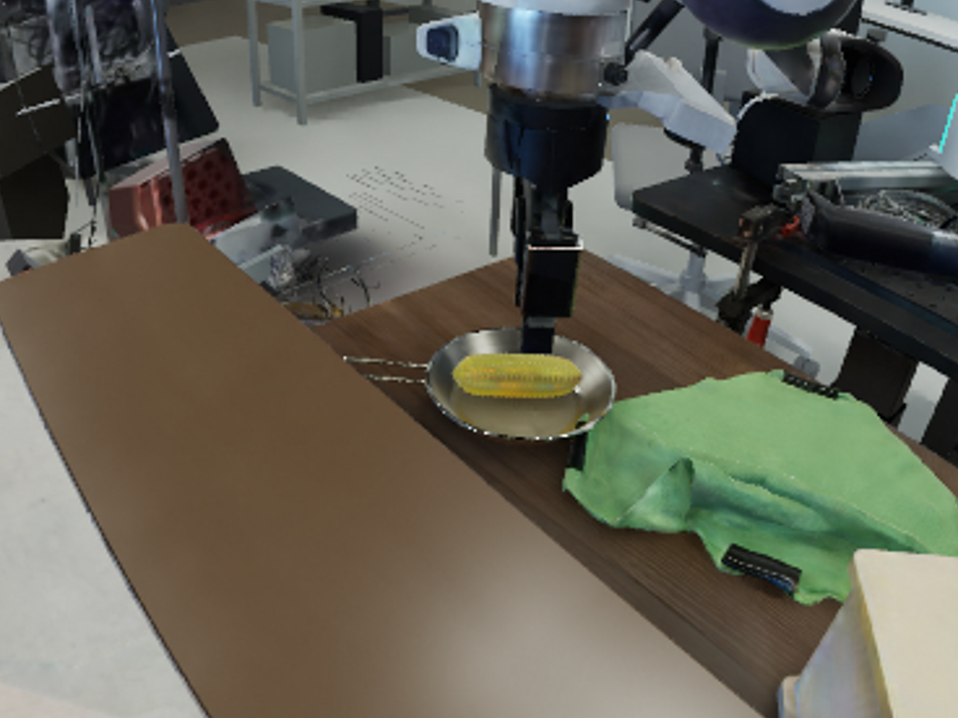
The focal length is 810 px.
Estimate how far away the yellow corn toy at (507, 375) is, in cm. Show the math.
Physical size ≈ 9.4 cm
Opposite edges: (452, 375), (582, 375)
Size in pixels = 582 − 452 = 130 px
Distance from the camera = focal length × physical size / size in pixels = 810 × 9.4 / 130 = 58.6 cm
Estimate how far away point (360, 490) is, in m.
0.336
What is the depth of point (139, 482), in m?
0.336
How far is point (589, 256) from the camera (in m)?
0.793
